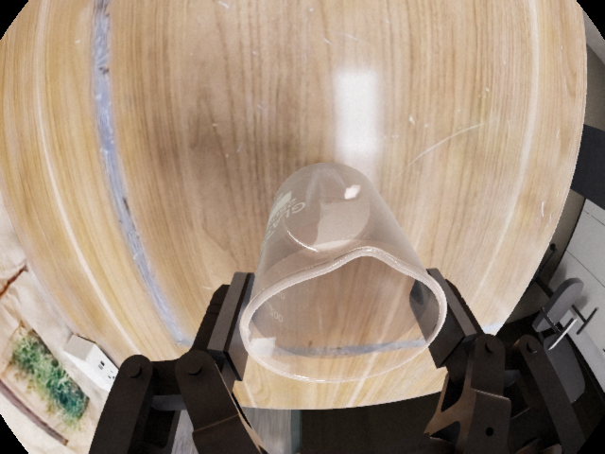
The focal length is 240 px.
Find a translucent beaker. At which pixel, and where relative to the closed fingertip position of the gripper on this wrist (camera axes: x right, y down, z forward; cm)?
(369, 286), offset (2.3, 0.9, 3.3)

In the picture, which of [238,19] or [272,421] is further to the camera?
[272,421]

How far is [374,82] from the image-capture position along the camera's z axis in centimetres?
13.1

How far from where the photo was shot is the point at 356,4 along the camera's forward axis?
105mm

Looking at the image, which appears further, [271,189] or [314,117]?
[271,189]

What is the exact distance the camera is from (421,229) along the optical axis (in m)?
0.18

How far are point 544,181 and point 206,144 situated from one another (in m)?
0.31

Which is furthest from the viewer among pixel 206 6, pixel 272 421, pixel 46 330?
pixel 272 421

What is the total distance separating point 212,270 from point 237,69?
158 mm

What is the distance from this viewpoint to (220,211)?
17.3 cm

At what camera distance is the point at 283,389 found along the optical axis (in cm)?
31.4

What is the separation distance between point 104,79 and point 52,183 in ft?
0.42

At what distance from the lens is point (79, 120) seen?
129 millimetres

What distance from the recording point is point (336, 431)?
1.15 metres

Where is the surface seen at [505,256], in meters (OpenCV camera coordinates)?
(0.220, 0.032, 0.200)

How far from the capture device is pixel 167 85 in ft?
0.42

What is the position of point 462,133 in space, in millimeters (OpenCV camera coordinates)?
(117, -68, 144)

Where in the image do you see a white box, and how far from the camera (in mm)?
[78, 350], 255 mm

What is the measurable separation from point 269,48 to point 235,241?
0.458 ft
